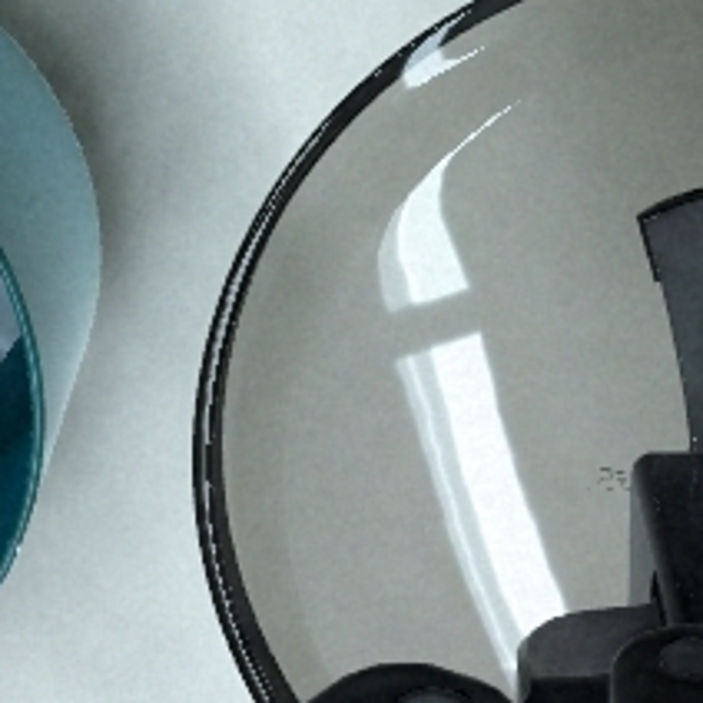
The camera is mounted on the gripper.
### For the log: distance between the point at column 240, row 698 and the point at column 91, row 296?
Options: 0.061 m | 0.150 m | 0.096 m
0.096 m

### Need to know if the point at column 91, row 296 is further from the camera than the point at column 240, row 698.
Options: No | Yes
No

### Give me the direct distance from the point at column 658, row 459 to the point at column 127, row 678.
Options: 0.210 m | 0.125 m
0.210 m

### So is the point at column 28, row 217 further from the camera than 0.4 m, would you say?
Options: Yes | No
No

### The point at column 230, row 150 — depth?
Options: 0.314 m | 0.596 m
0.314 m

